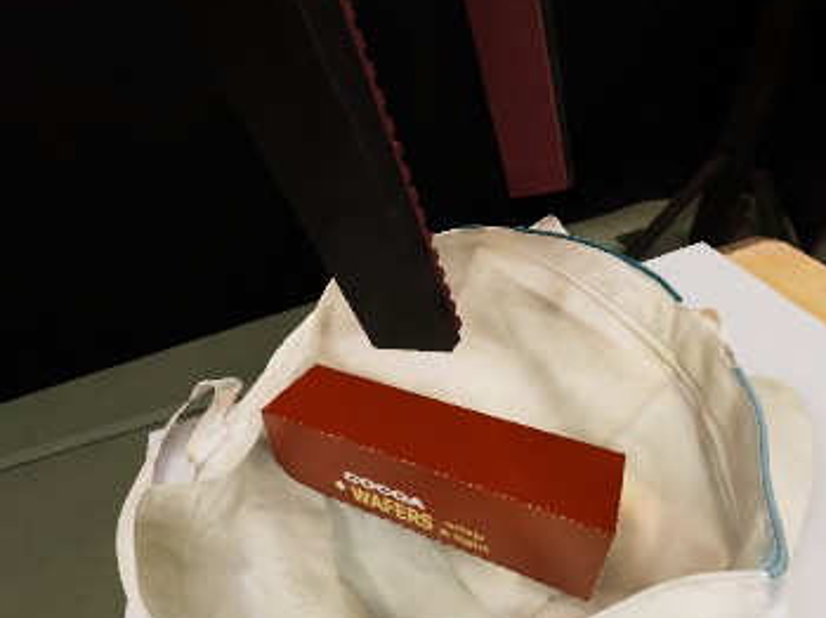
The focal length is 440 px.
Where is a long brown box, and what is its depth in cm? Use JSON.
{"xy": [569, 529], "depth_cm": 18.0}
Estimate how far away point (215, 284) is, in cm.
129.9
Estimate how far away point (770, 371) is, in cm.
30.7
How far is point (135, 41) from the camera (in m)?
0.90
